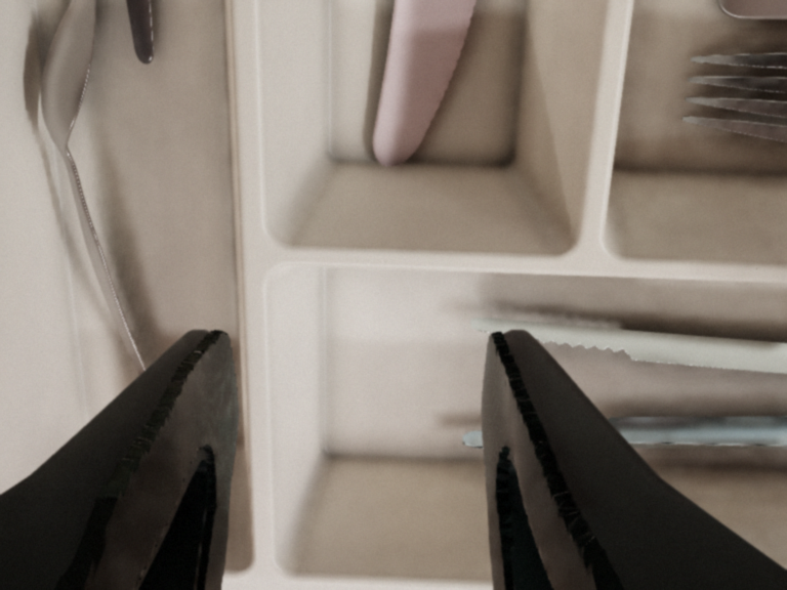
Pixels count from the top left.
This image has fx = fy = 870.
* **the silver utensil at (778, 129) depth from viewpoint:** 236 mm
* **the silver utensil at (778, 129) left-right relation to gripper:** right
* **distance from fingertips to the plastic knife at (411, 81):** 153 mm
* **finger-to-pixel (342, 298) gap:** 167 mm
